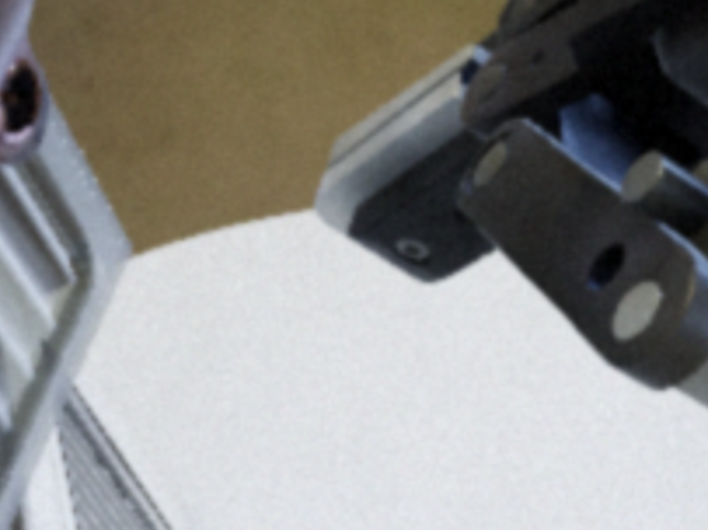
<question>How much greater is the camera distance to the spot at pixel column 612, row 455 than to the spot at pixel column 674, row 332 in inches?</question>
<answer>32.4 in</answer>
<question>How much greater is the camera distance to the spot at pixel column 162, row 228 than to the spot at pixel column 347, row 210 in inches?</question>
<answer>71.3 in</answer>
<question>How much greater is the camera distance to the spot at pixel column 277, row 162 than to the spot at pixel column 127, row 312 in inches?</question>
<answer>38.7 in</answer>
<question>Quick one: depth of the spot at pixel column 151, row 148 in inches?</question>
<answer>83.6 in</answer>
